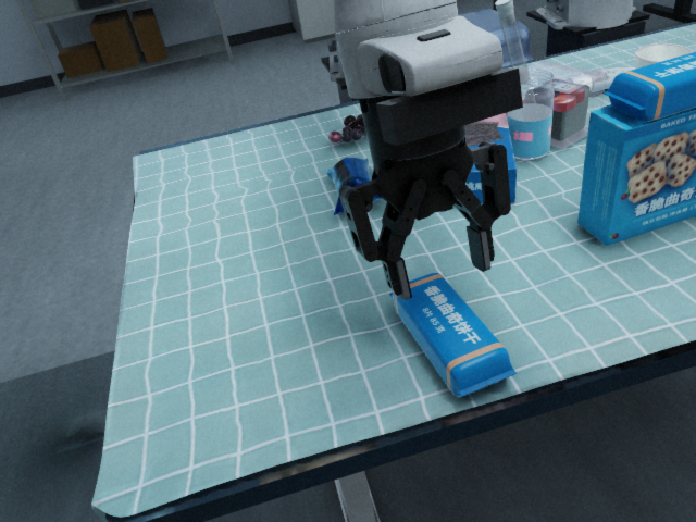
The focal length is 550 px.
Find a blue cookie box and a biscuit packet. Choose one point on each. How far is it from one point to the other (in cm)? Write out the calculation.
Blue cookie box: at (620, 203), depth ~ 55.9 cm
Biscuit packet: at (473, 369), depth ~ 44.2 cm
Gap across the image ~ 22.8 cm
Depth gap = 55.9 - 44.2 = 11.7 cm
Distance = sqrt(gap across the image**2 + depth gap**2) = sqrt(22.8**2 + 11.7**2) = 25.6 cm
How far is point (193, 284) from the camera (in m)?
0.644
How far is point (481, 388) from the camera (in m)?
0.461
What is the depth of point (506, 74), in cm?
35.0
